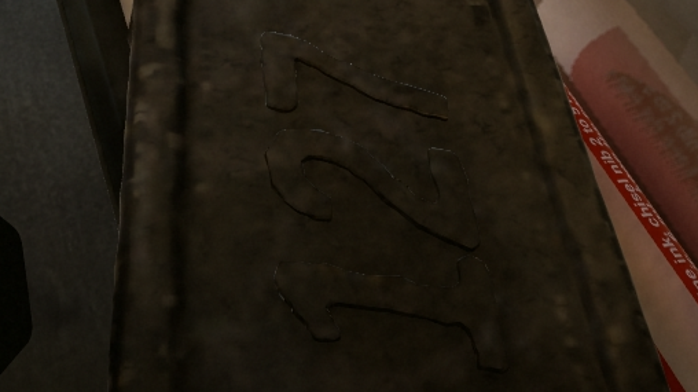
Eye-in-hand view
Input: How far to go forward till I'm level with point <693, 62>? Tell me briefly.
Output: It's 1.6 inches.
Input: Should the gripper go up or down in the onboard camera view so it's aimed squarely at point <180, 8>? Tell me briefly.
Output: Direction: up.
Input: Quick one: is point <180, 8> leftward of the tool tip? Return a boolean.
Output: true
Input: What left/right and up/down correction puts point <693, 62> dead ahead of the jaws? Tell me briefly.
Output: That's 1.6 inches to the right and 0.6 inches up.
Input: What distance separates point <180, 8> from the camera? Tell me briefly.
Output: It's about 4.1 inches away.
